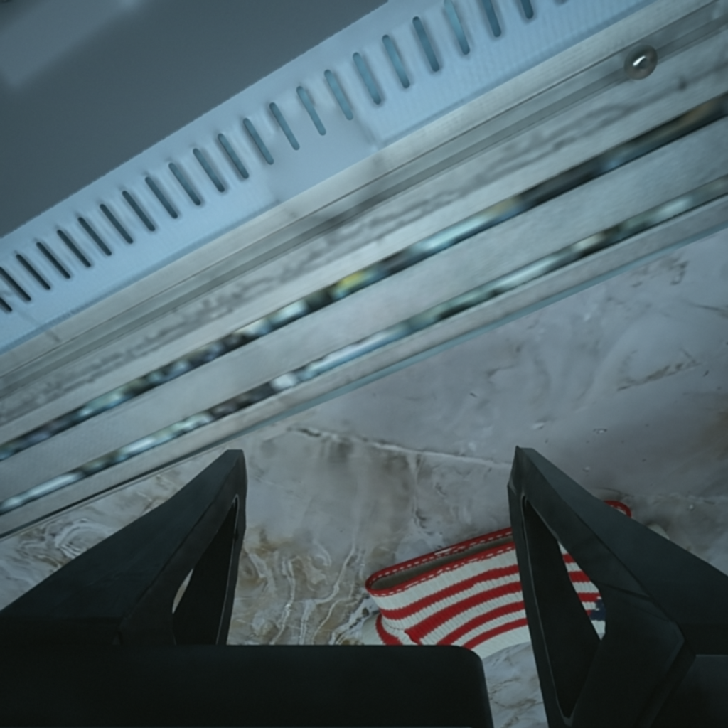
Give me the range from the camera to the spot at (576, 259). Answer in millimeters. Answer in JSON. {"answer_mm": 247}
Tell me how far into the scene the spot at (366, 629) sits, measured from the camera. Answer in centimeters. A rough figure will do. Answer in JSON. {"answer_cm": 36}
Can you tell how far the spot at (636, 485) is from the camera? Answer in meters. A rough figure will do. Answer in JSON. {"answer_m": 0.31}
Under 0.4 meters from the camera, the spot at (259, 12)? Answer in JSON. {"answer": true}
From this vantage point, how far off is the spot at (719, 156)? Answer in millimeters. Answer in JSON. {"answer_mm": 218}
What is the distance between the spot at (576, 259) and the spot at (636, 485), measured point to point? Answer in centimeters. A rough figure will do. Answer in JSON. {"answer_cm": 14}
